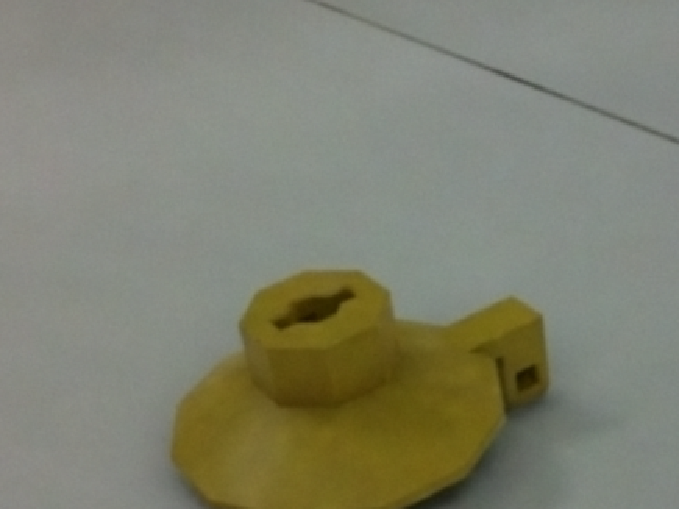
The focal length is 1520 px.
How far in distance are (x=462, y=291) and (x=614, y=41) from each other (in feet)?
0.719

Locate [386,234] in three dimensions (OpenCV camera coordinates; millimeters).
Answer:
(13, -5, 439)

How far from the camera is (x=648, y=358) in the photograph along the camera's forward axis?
0.374 m

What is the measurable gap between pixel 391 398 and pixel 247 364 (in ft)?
0.124

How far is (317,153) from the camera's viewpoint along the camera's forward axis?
495mm

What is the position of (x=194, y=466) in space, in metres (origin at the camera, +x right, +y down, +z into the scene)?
(-0.031, 0.045, 0.317)

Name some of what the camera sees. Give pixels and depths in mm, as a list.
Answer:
- lid (408, 428): 308 mm

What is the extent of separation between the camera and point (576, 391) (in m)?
0.360

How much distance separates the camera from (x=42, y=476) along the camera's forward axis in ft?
1.074

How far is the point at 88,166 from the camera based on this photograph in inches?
19.19

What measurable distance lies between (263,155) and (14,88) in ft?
0.378

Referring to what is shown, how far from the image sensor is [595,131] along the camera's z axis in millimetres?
510

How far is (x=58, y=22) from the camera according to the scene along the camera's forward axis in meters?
0.626

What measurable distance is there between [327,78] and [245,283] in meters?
0.166

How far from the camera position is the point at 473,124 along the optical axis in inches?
20.38
